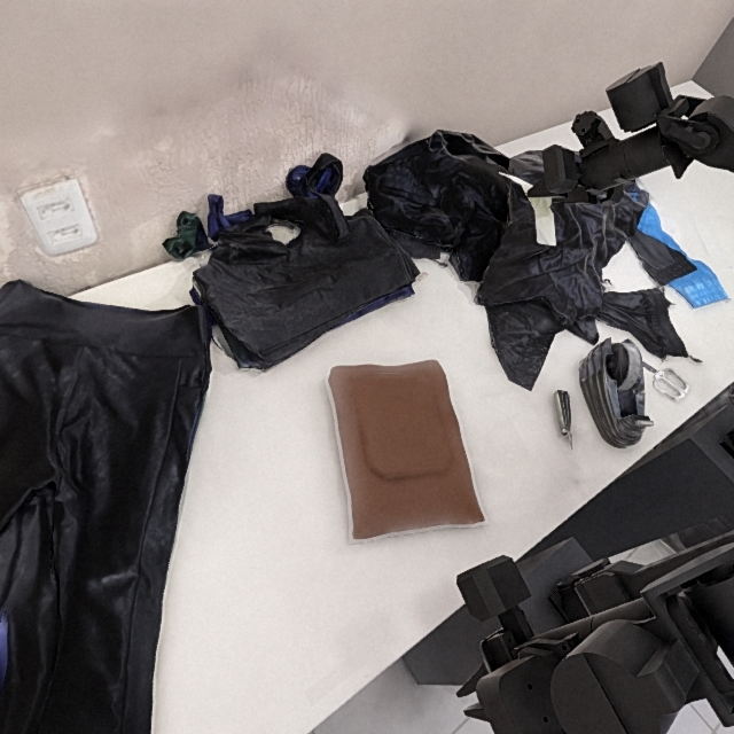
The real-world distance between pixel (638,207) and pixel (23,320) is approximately 1217 millimetres.
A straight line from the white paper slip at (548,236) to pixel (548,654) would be 658 millimetres long.
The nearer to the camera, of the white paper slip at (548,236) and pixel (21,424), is pixel (21,424).
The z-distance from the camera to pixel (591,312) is 1003 millimetres.
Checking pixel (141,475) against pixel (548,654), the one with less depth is pixel (548,654).
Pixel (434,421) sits 801 millimetres from the camera.
